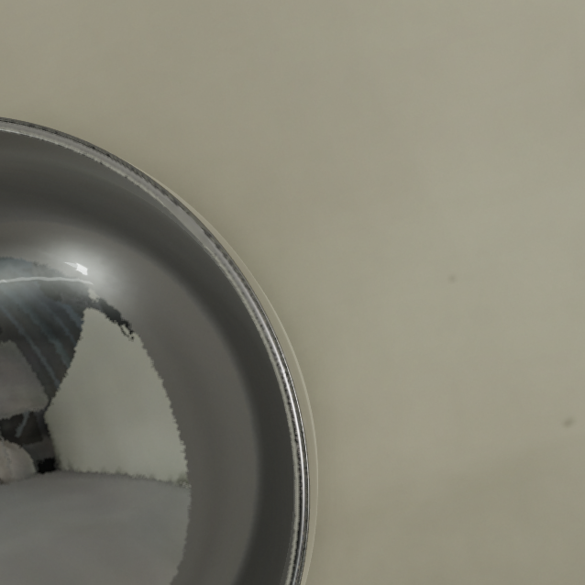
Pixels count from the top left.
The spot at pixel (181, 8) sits 23.3 cm from the camera.
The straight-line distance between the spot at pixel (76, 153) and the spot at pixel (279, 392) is 6.3 cm.
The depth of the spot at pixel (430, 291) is 21.6 cm.
